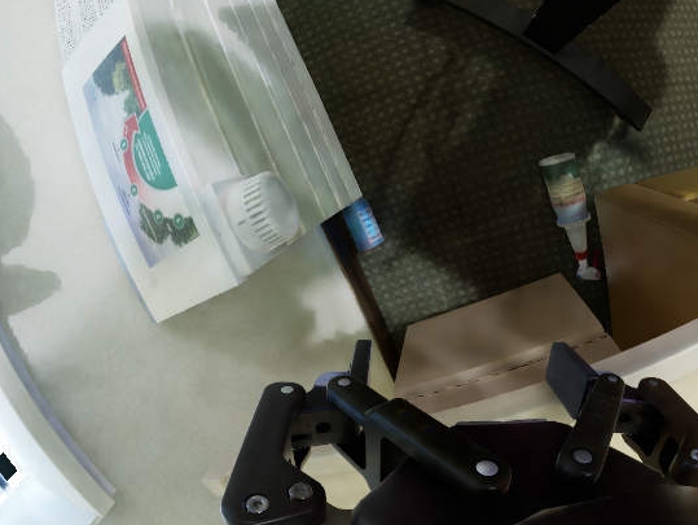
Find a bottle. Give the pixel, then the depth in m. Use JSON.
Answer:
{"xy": [558, 166], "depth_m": 0.618}

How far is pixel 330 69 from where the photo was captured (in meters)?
0.756

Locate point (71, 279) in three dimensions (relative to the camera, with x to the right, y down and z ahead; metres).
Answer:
(-0.248, 0.007, 0.241)

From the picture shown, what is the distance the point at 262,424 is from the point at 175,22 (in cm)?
37.9

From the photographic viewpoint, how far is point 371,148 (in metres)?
0.794

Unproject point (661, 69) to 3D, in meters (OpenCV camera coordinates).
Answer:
(0.741, -0.515, 0.513)

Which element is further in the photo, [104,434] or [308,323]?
[308,323]

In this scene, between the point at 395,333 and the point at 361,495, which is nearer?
the point at 361,495

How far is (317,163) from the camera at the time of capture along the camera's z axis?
50.3 cm

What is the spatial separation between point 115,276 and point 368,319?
0.625m

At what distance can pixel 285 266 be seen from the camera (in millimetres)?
585

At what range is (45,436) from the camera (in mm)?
158

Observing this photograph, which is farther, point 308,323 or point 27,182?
point 308,323

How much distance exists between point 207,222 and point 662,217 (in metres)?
0.559

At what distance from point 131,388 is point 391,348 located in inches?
29.13

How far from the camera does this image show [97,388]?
23.0cm

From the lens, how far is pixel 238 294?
0.452 metres

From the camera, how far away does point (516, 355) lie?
50.7cm

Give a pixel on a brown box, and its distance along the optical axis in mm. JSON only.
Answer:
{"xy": [499, 336], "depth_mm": 583}
